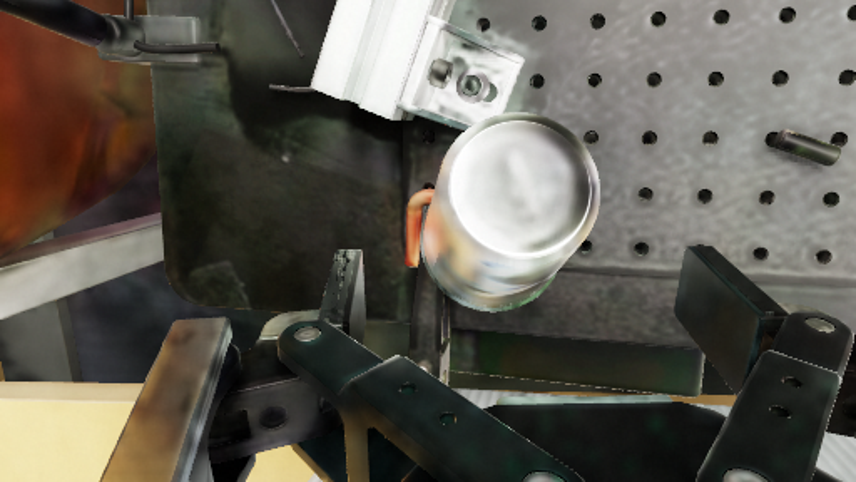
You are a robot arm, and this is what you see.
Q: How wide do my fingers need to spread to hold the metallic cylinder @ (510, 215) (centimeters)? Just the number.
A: 4.9
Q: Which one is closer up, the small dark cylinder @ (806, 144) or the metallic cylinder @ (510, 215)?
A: metallic cylinder
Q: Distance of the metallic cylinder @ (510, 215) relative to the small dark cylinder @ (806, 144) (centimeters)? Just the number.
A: 14.8
